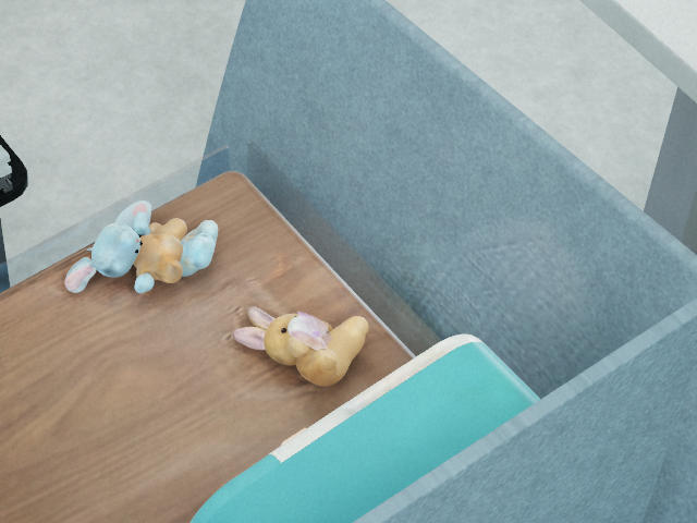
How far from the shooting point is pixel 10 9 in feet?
7.798

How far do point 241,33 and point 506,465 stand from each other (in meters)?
0.535

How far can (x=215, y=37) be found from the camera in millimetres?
2366

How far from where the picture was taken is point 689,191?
6.719 feet

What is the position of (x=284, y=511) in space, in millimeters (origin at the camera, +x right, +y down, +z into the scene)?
(-34, 135, 1034)

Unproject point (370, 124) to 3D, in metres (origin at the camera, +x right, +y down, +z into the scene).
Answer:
(0.015, -0.093, 1.302)

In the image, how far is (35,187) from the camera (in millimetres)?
2203

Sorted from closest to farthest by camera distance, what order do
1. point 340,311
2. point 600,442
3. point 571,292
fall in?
point 600,442
point 571,292
point 340,311

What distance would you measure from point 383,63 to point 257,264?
16.7 centimetres

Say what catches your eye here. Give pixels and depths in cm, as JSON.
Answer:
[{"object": "light blue plush toy", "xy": [167, 264], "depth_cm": 129.3}, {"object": "toy bunny", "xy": [312, 353], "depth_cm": 124.9}]

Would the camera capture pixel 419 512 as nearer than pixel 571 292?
Yes

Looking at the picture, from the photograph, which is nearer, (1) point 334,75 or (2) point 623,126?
(1) point 334,75

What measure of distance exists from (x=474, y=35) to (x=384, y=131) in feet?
3.683

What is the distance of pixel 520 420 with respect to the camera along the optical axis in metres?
0.916

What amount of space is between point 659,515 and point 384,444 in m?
0.238

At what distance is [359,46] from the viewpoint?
1288mm

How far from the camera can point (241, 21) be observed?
4.489 ft

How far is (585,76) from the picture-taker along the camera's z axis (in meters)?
2.358
